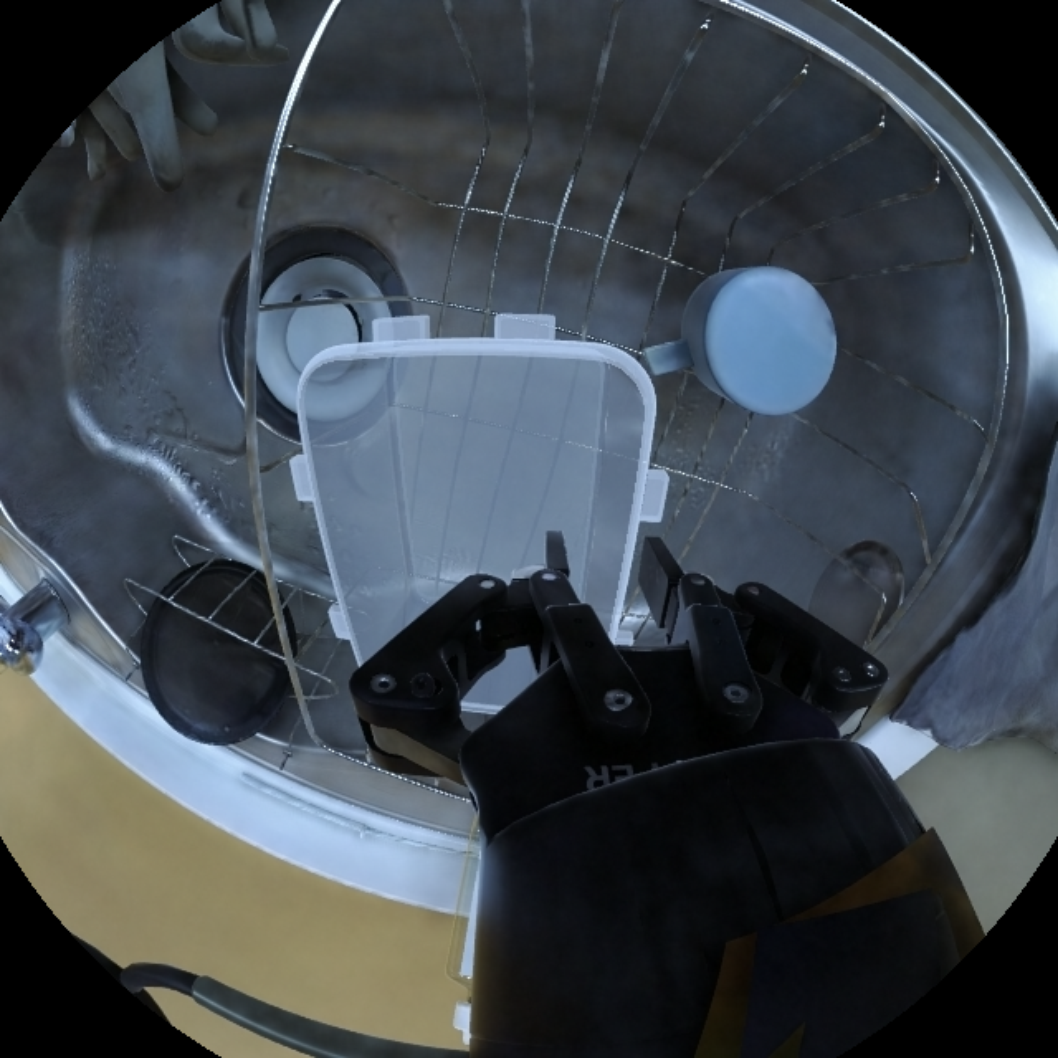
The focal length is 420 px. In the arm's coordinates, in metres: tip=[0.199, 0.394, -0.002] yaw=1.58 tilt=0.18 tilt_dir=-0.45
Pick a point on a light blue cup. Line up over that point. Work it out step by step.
Light blue cup: at (761, 357)
Going straight down, the gripper lands at: (595, 490)
Gap right in the image ≈ 0.070 m
Gap up in the image ≈ 0.084 m
Image right, in the arm's axes = (cos(yaw), sin(yaw)) = (cos(1.58), sin(1.58)) = (-0.009, 1.000)
Image up, in the arm's axes = (-sin(yaw), cos(yaw)) = (-1.000, -0.009)
Move = gap right × image right + gap up × image up = 0.070 × (-0.009, 1.000) + 0.084 × (-1.000, -0.009) = (-0.085, 0.069) m
Target = tip + move = (0.199, 0.394) + (-0.085, 0.069) = (0.114, 0.463) m
Distance to move = √((-0.085)² + 0.069²) = 0.109 m
Already lined up (within 0.02 m)? 0.109 ≥ 0.02, so no
